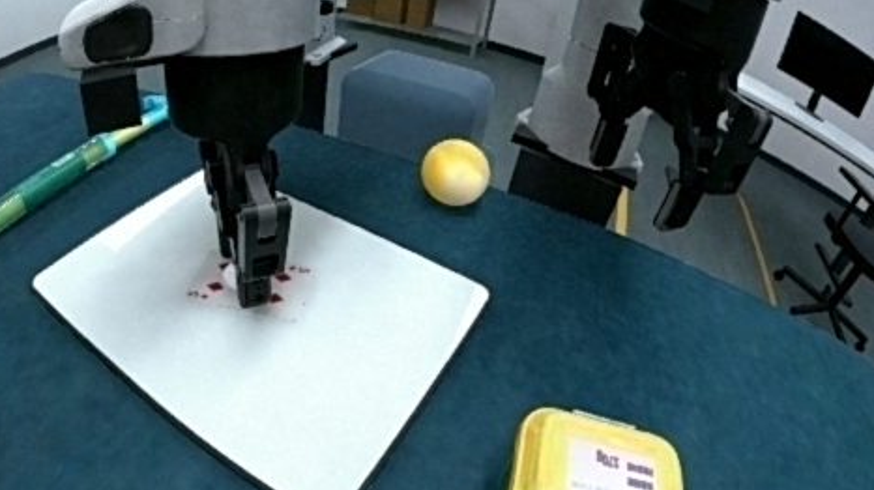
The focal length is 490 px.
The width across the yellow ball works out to 2.3 inches.
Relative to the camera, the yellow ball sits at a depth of 16.5 inches.
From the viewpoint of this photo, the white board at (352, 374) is 11.9 inches away.
